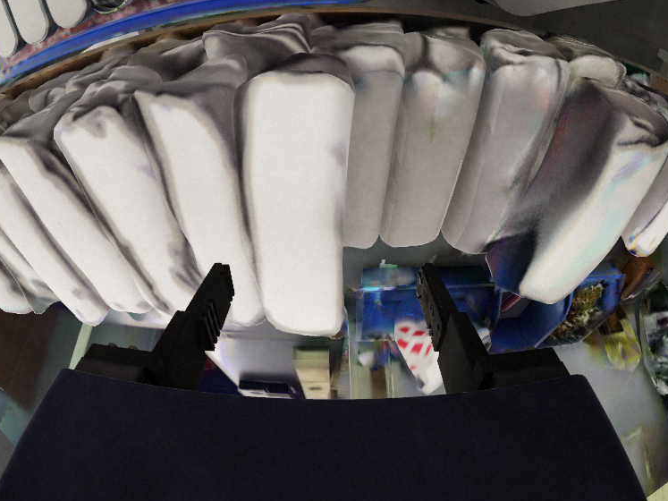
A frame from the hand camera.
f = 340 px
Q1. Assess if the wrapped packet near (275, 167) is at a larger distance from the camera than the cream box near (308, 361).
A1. No.

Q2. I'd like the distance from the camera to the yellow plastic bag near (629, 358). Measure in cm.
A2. Close to 44.5 cm.

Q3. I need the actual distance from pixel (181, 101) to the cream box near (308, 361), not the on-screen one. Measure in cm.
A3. ~59.9 cm

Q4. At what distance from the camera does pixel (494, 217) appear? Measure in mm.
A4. Estimated at 261 mm.

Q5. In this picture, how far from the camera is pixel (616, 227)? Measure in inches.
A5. Close to 7.8 in.

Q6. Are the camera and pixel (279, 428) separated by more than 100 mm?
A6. No.

